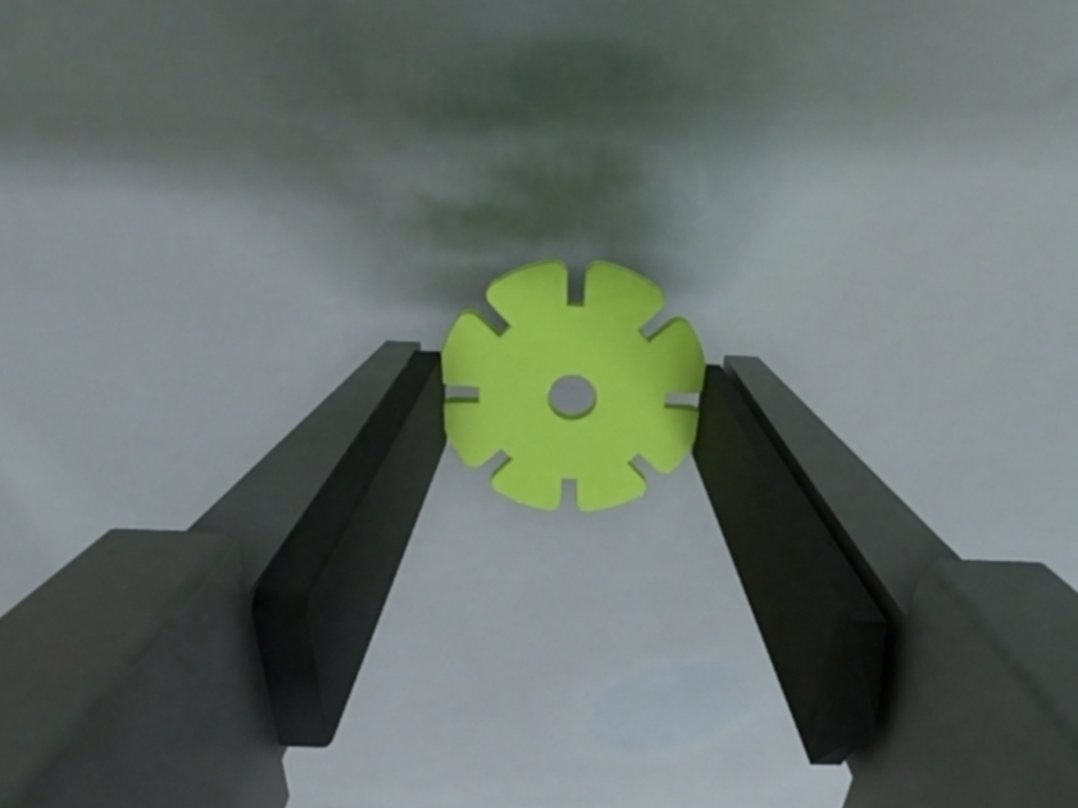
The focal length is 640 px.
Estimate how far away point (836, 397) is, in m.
0.125
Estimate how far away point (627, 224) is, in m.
0.097
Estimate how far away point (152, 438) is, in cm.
10.7
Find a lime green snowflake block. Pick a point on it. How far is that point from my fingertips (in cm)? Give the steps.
Where the fingertips would meet: at (570, 401), depth ≈ 7.9 cm
Lime green snowflake block: at (632, 399), depth ≈ 7.7 cm
Forward = object depth − fingertip depth = 7.7 − 7.9 = -0.2 cm
Right of the fingertips ≈ 0.8 cm
Down from the fingertips ≈ 0.0 cm
Distance = √(forward² + right² + down²) = √((-0.2)² + 0.8² + 0.0²) = 0.8 cm
